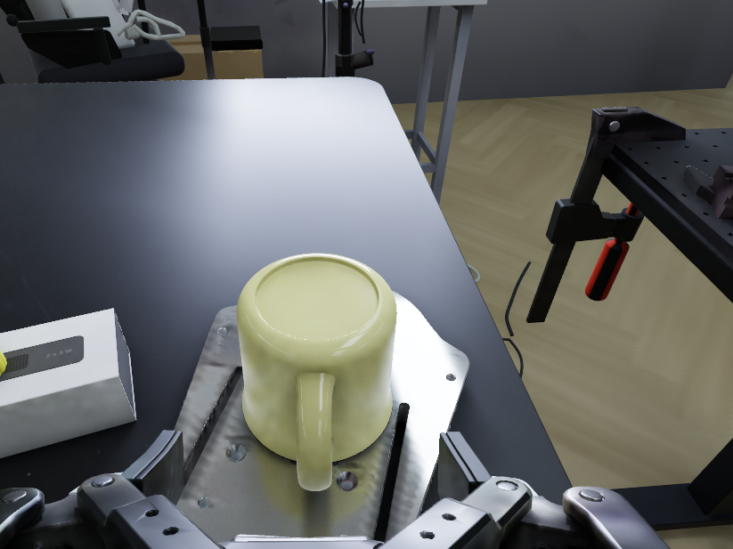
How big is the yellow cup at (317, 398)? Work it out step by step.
True size ≈ 12.8 cm
Edges: (317, 252), (317, 490)
Size in pixels = 490 − 252 = 238 px
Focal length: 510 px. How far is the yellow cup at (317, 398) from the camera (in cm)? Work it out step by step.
Distance = focal length × true size / size in pixels = 510 × 12.8 / 238 = 27.4 cm
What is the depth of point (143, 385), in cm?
35.9
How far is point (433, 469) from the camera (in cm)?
29.1
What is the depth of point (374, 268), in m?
0.461
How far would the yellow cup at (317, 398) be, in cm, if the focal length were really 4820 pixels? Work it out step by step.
Distance = focal length × true size / size in pixels = 4820 × 12.8 / 238 = 259.2 cm
